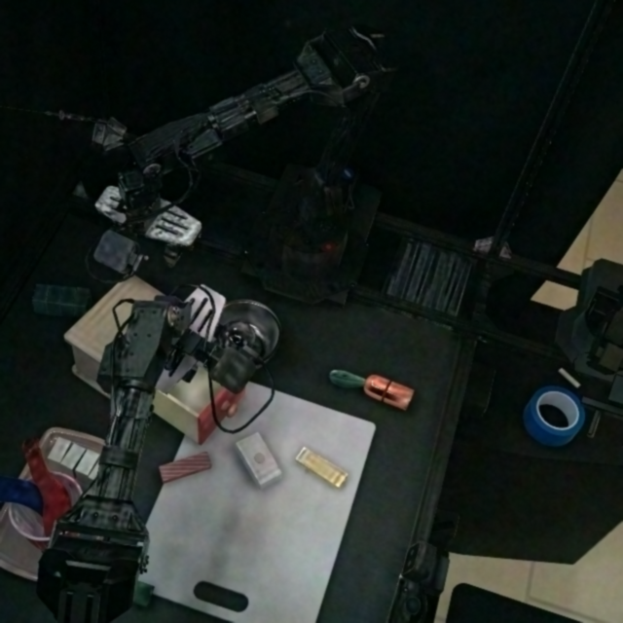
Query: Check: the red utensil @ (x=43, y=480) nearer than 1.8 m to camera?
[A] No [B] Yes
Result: B
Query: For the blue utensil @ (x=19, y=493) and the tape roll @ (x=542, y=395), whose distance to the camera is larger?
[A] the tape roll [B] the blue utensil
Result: A
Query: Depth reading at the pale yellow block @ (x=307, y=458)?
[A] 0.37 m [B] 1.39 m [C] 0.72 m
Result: B
